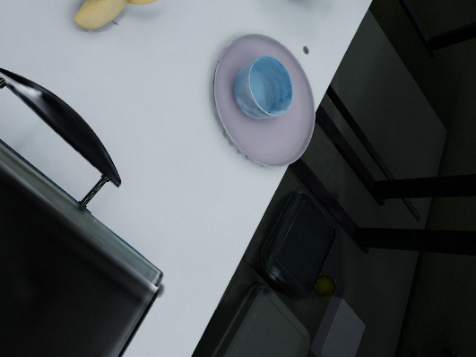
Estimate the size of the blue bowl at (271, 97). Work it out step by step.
Actual size ~ 10.7 cm
Edge pixels: (250, 63), (276, 116)
Size in pixels = sqrt((276 - 250)**2 + (116 - 63)**2) = 59 px
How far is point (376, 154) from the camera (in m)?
2.031
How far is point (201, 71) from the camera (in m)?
0.687
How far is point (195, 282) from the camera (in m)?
0.613
